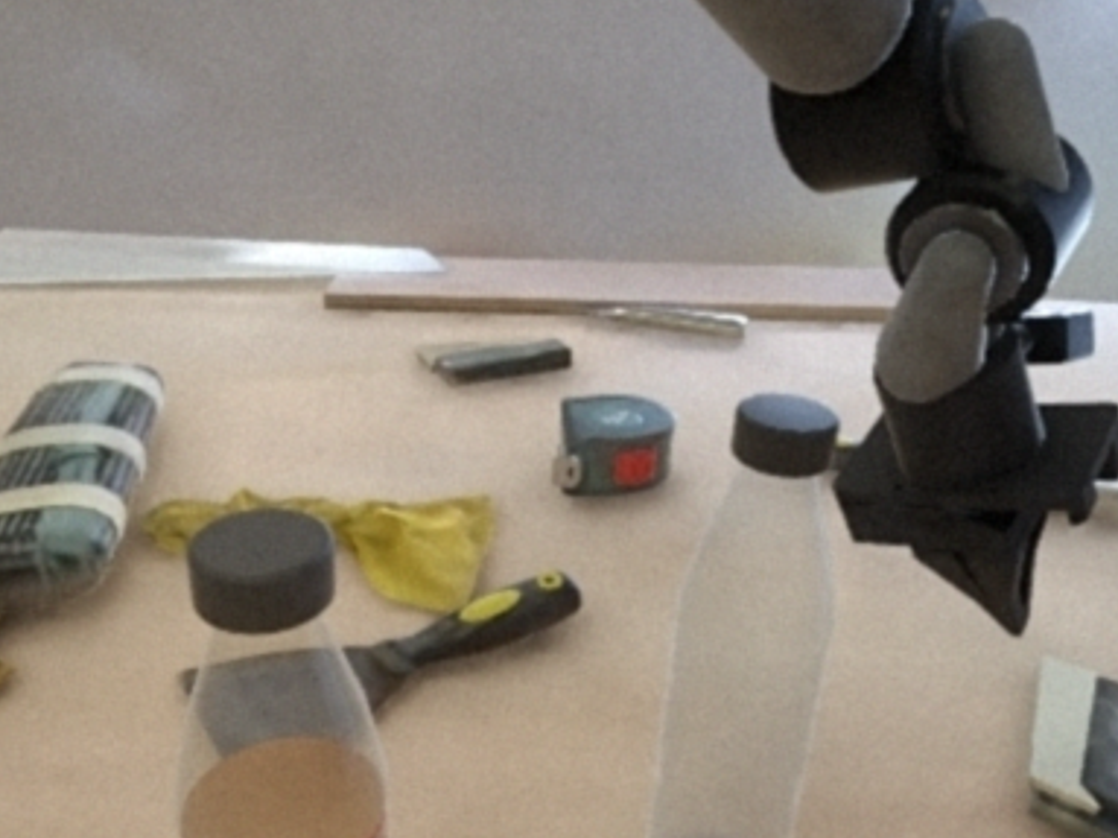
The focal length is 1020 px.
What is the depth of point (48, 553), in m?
0.521
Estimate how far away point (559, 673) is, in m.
0.518
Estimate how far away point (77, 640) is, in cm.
51.9
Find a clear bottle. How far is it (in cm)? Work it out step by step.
Position in the image: (754, 734)
Opposite edges: (665, 680), (820, 703)
Apparent size = √((820 − 665)² + (703 − 680)²) = 157 px
Physical size ≈ 5.3 cm
Distance = focal length × physical size / apparent size = 1020 × 5.3 / 157 = 34.4 cm
